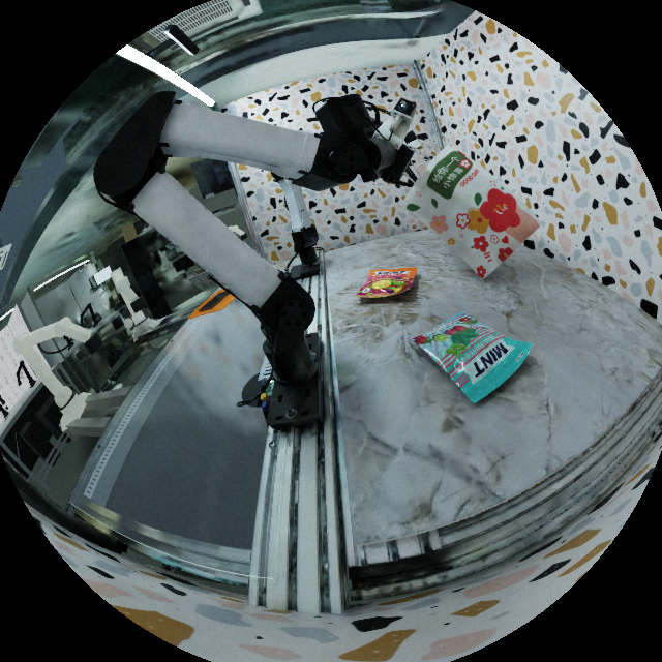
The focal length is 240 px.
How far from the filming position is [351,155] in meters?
0.25

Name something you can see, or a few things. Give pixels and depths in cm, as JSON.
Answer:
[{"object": "teal snack bag", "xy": [485, 362], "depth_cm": 26.7}, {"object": "white paper bag", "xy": [487, 220], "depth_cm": 39.3}]

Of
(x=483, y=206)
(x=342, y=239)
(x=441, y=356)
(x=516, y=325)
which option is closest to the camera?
(x=441, y=356)

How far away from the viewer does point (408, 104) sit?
0.858 feet

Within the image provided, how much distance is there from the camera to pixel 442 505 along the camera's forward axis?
16.5 cm

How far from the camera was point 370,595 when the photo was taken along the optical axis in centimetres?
12.7

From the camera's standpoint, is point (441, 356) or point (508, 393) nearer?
point (508, 393)

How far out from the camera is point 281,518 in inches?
7.58

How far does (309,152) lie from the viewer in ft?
0.75

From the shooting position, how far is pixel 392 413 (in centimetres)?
27.6

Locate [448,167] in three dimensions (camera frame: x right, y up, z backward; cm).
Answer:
(23.8, 33.3, -37.3)

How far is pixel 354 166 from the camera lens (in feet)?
0.84

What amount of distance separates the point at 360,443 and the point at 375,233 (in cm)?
109.2

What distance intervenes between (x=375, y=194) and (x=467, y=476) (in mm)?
1179

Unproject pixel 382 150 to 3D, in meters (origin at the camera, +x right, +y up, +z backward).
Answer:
(0.072, 0.255, -0.271)

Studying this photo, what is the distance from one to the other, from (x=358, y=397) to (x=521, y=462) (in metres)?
0.22

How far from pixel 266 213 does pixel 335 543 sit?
1.23 meters

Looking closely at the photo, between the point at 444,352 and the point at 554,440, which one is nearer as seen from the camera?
the point at 554,440
